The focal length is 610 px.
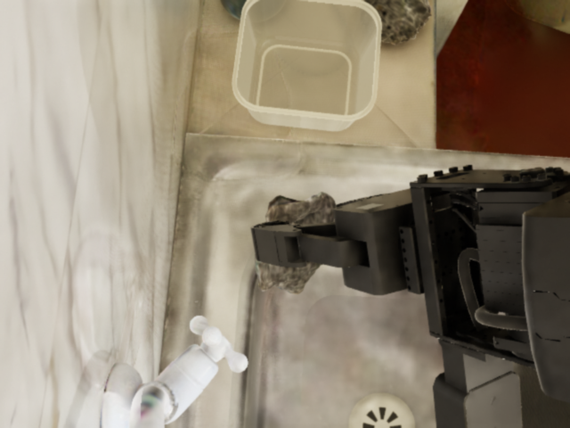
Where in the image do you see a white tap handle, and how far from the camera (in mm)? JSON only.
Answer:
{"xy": [215, 345], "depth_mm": 404}

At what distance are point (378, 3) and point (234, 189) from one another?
26.3cm

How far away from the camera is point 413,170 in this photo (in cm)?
64.6

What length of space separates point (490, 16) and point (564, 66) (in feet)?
0.77

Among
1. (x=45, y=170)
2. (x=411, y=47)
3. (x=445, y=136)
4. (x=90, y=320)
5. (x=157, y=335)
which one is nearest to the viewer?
(x=45, y=170)

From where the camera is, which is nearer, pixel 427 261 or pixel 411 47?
pixel 427 261

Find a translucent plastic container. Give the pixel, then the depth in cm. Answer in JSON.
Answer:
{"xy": [327, 77], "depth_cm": 68.5}

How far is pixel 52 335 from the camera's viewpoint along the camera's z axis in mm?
296

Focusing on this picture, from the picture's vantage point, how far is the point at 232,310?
612 millimetres

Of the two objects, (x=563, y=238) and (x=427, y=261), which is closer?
(x=563, y=238)

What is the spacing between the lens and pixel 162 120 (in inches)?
20.50

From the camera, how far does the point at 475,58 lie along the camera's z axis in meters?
1.60

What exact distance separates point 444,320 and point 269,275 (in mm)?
213

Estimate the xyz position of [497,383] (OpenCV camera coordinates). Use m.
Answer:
(0.128, 0.102, 0.365)

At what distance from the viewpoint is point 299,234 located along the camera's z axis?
0.42 m

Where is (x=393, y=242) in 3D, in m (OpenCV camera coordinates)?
(0.068, 0.018, 0.379)

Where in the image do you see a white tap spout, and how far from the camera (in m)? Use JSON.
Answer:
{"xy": [154, 396], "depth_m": 0.342}

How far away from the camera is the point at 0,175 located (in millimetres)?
230

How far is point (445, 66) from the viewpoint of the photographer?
159.4 centimetres

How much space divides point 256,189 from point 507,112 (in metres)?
1.13
